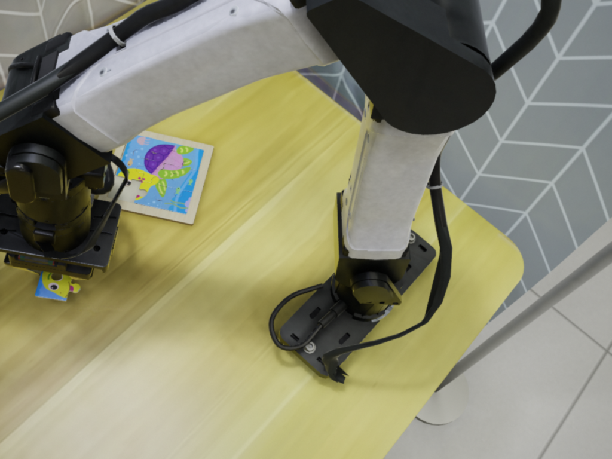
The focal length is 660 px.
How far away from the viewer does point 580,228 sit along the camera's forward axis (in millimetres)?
772

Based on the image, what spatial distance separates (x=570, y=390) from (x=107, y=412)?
1.222 metres

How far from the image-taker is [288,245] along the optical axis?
2.467ft

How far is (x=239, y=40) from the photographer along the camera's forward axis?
1.151 ft

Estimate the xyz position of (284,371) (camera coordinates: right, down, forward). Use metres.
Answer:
(-0.022, 0.146, 0.683)

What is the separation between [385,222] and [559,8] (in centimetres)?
23.7

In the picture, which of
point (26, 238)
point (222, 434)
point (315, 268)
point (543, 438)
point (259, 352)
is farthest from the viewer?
point (543, 438)

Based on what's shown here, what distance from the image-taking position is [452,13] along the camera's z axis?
35.3 cm

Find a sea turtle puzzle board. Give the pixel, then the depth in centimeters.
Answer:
(129, 192), 74.6 centimeters

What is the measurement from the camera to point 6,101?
0.379 metres

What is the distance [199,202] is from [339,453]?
0.312 m

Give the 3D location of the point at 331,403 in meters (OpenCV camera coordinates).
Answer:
(0.026, 0.177, 0.676)

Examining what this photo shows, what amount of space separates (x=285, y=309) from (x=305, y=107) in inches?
10.91

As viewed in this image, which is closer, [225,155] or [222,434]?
[222,434]

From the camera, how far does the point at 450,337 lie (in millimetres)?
733

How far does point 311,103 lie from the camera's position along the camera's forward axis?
85.3cm

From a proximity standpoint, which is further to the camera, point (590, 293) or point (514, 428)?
point (590, 293)

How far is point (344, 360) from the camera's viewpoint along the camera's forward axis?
0.671 m
